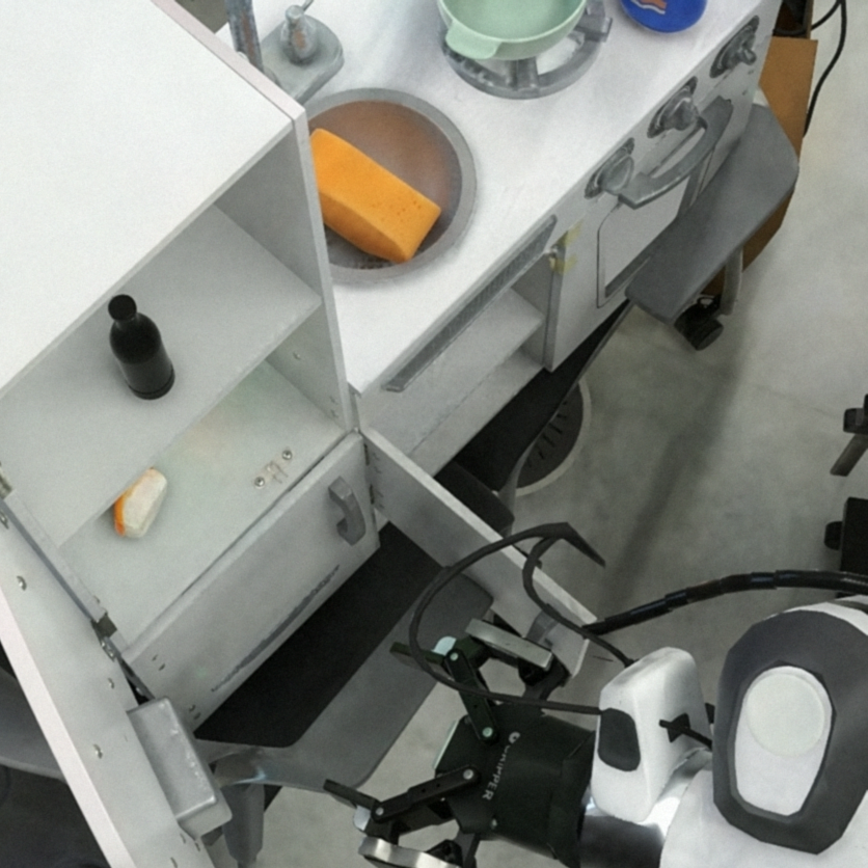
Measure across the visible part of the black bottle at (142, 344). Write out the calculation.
True size ≈ 3.0 cm
Opposite edges: (115, 357), (160, 336)
Apparent size = √((160 − 115)² + (357 − 336)²) = 50 px
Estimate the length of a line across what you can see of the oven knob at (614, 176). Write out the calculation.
True size ≈ 3.3 cm
Opposite edges: (606, 190), (630, 155)
Apparent size = √((630 − 606)² + (190 − 155)²) = 42 px
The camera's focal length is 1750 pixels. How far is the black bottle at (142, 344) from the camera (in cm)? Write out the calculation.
Depth = focal length × true size ÷ apparent size = 1750 × 3.0 ÷ 50 = 105.0 cm
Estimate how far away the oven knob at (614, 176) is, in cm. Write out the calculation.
Depth = focal length × true size ÷ apparent size = 1750 × 3.3 ÷ 42 = 137.5 cm
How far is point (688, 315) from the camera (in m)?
2.207
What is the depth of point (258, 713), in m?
1.661
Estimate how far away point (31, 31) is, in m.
0.961
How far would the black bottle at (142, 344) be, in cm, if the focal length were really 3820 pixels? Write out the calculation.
Depth = focal length × true size ÷ apparent size = 3820 × 3.0 ÷ 50 = 229.2 cm
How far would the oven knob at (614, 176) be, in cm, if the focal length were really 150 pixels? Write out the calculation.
Depth = focal length × true size ÷ apparent size = 150 × 3.3 ÷ 42 = 11.8 cm
